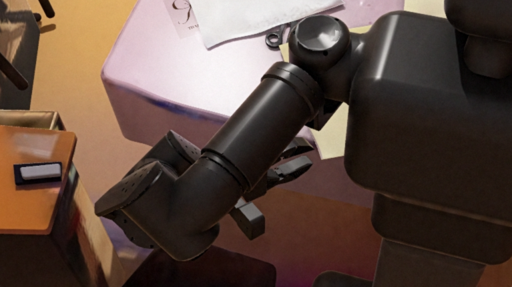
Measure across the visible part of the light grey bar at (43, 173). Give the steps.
Real size ≈ 9.8 cm
Edges: (14, 175), (61, 172)
Size in the image = √((61 − 14)² + (175 − 172)²) = 47 px
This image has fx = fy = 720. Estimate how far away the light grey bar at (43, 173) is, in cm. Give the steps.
Distance = focal length × real size / size in the image = 720 × 9.8 / 47 = 150.1 cm
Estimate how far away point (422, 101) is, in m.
0.90
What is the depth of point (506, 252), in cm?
110.6
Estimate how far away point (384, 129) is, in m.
0.93
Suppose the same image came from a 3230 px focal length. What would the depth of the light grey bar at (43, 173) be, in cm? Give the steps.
Distance = focal length × real size / size in the image = 3230 × 9.8 / 47 = 673.5 cm
